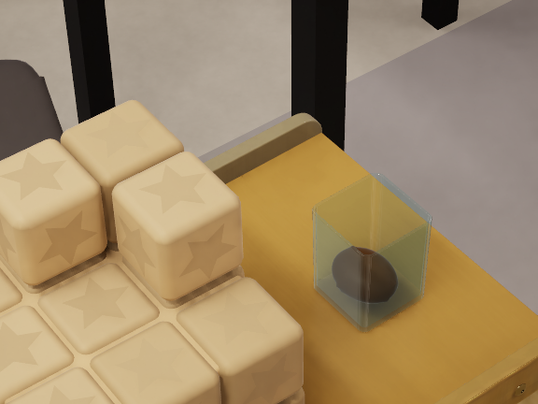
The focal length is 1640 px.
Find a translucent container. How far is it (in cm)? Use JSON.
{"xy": [395, 232], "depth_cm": 112.2}
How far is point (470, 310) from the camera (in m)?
1.12
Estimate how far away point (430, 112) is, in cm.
274.9
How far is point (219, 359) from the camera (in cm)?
94.4
